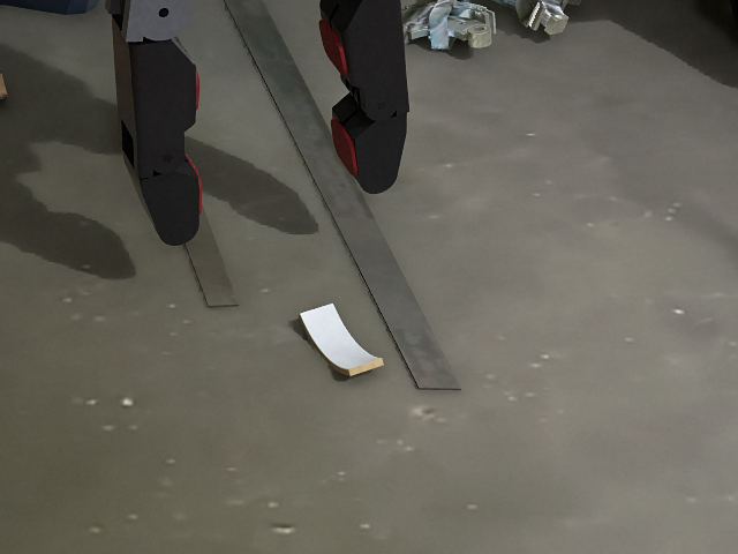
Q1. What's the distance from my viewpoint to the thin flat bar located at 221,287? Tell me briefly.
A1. 117.1 centimetres.

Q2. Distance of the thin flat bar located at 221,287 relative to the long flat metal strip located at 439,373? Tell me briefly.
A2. Best guess: 15.3 centimetres.

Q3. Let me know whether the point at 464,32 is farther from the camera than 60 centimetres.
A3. Yes

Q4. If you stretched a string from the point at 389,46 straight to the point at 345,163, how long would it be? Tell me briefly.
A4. About 9.3 centimetres, straight-line.

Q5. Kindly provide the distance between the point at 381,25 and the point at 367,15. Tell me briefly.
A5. Roughly 1.2 centimetres in a straight line.

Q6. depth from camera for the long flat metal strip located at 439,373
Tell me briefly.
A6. The camera is 111.6 centimetres from the long flat metal strip located at 439,373.

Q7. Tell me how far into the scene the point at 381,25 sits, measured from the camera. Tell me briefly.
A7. It's 109.3 centimetres away.

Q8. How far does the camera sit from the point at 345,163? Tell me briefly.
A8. Looks like 116.5 centimetres.

